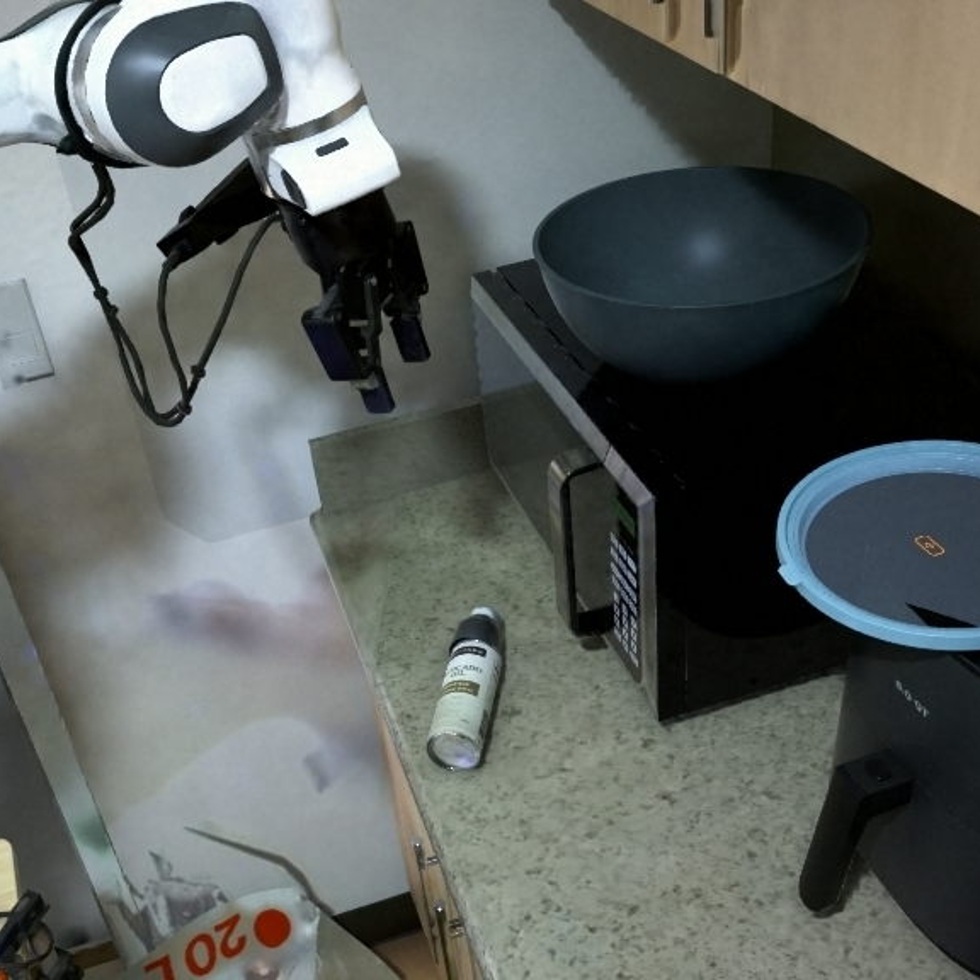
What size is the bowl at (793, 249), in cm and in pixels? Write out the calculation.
Actual size: about 25.9 cm
Edges: (543, 277), (857, 277)
Size in the image = 857 - 543 = 314 px
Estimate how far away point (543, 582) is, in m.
1.383
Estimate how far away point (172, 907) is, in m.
1.856
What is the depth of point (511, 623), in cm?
133.4
